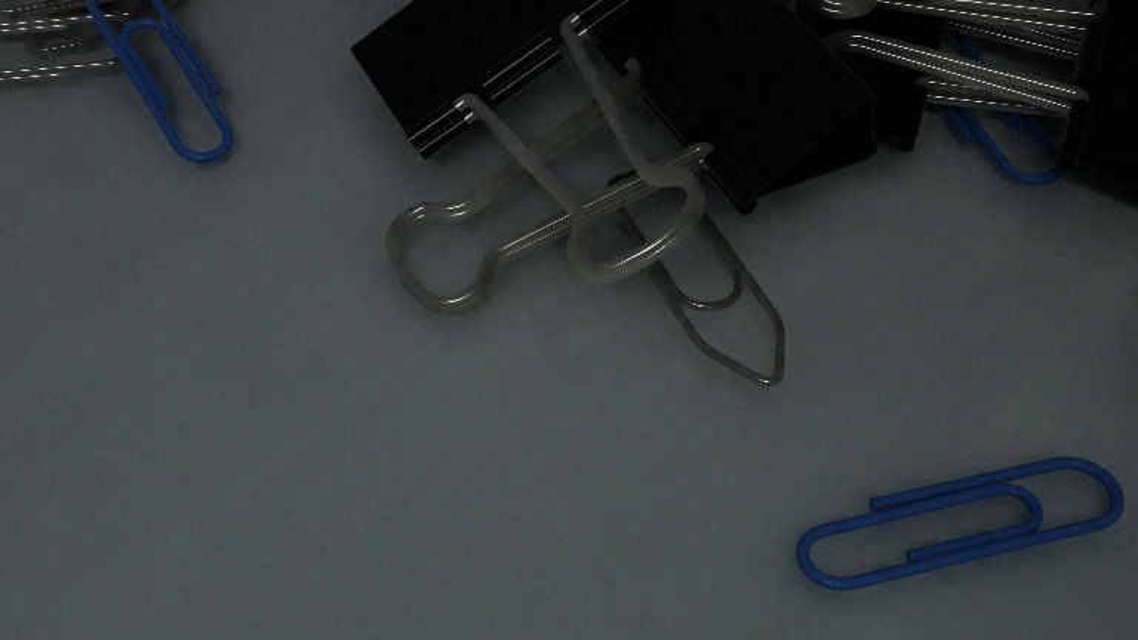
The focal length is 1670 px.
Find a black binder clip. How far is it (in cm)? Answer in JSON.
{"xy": [428, 89], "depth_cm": 16.4}
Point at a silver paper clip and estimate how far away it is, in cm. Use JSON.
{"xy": [710, 237], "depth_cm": 15.7}
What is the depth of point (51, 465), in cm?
14.5
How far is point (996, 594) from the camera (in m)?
0.132
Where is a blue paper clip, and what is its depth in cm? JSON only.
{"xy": [1018, 541], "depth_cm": 13.2}
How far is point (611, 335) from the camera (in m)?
0.152
